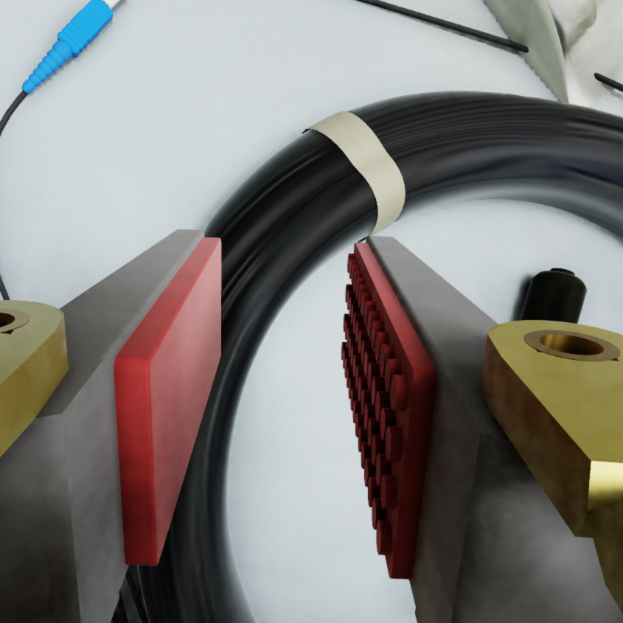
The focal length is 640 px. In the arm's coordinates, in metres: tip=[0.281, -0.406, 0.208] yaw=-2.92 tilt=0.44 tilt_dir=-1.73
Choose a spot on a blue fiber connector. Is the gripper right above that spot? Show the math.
Blue fiber connector: at (66, 46)
Where the gripper would land: (227, 340)
Gap right in the image ≈ -0.065 m
Gap up in the image ≈ 0.115 m
Image right, in the arm's axes = (cos(yaw), sin(yaw)) = (cos(-2.92), sin(-2.92)) = (-0.976, -0.220)
Image up, in the arm's axes = (-sin(yaw), cos(yaw)) = (0.220, -0.976)
Move = gap right × image right + gap up × image up = -0.065 × (-0.976, -0.220) + 0.115 × (0.220, -0.976) = (0.089, -0.098) m
Target = tip + move = (0.281, -0.406) + (0.089, -0.098) = (0.370, -0.504) m
Length of the move = √(0.089² + (-0.098)²) = 0.132 m
Lined up (within 0.02 m)? 0.132 ≥ 0.02, so no
